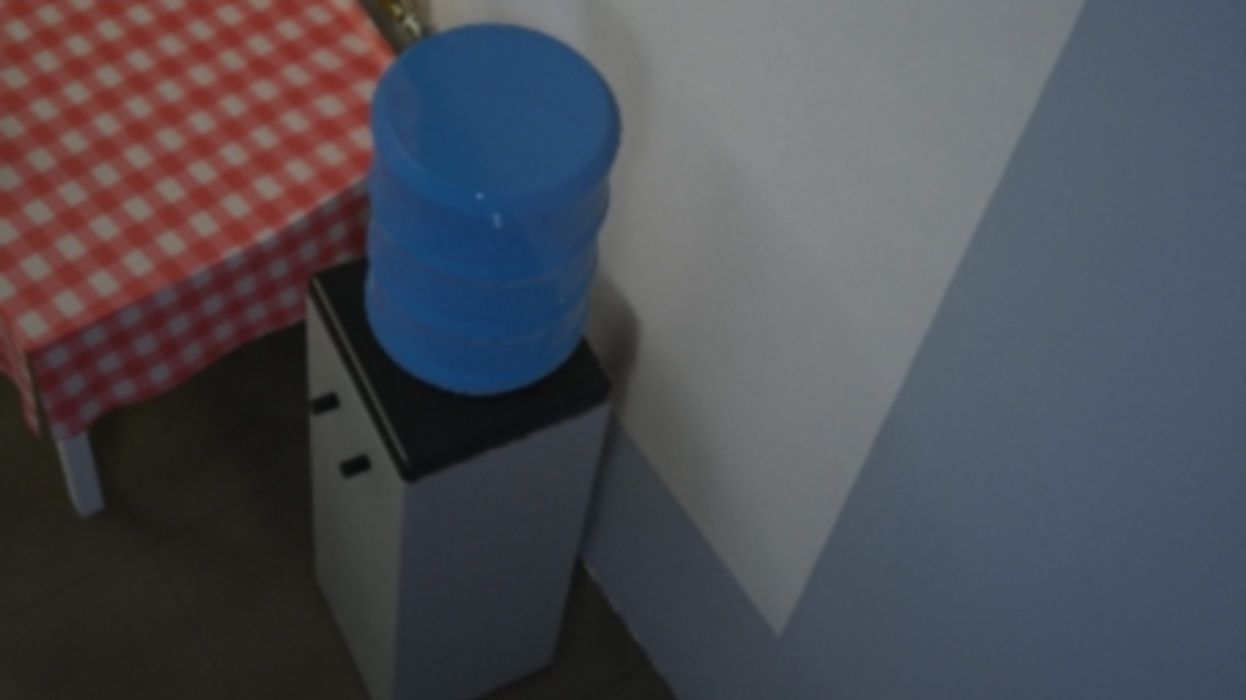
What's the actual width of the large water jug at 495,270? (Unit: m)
Approximately 0.26 meters
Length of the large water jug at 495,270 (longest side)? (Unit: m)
Approximately 0.44 meters
